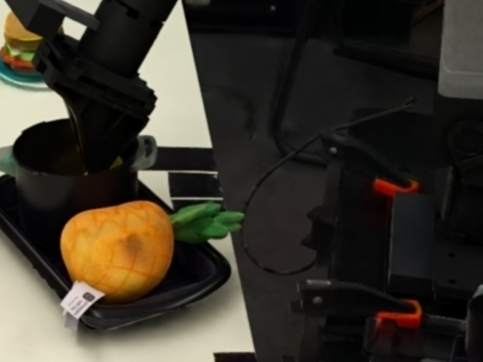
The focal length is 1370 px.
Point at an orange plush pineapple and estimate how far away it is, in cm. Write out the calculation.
Location: (138, 240)
Endpoints: (119, 205), (160, 282)
Apparent size = sqrt((160 - 119)^2 + (282 - 205)^2) = 87 px
True size ≈ 7.3 cm
Distance from the camera = focal length * true size / apparent size = 1370 * 7.3 / 87 = 115.0 cm
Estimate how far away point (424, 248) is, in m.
1.19
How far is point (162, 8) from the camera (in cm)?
114.8
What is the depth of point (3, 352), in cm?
110.3
